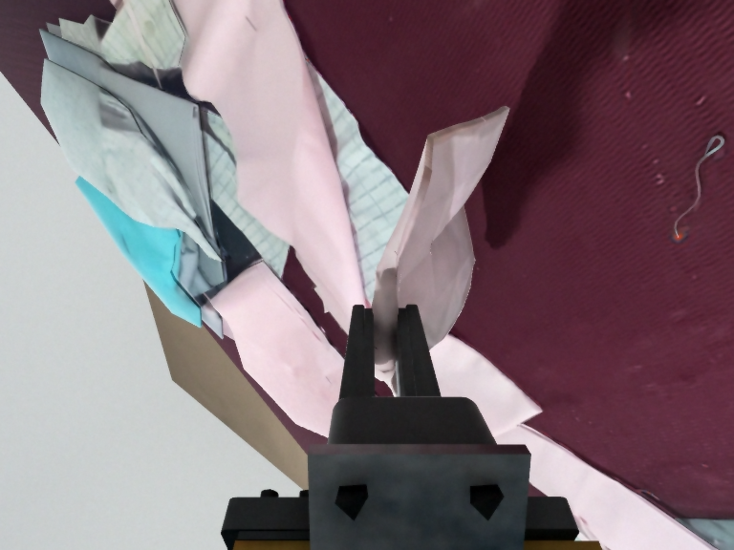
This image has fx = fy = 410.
<question>Could you estimate how far the pink fabric seen at (270, 349) is from the camera? Use mm.</question>
<answer>498</answer>
<question>i need the depth for the checked fabric seen at (270, 243)
Use mm.</question>
<answer>423</answer>
<question>What's the camera depth reading for the surface at (130, 32)? Use mm.</question>
<answer>383</answer>
<question>In terms of distance to the camera, which is greater: the surface at (477, 215) or the crumpled light grey cloth seen at (142, 171)?</question>
<answer>crumpled light grey cloth seen at (142, 171)</answer>
<question>How far away from the viewer does the surface at (603, 306) sit? Use mm.</question>
<answer>260</answer>
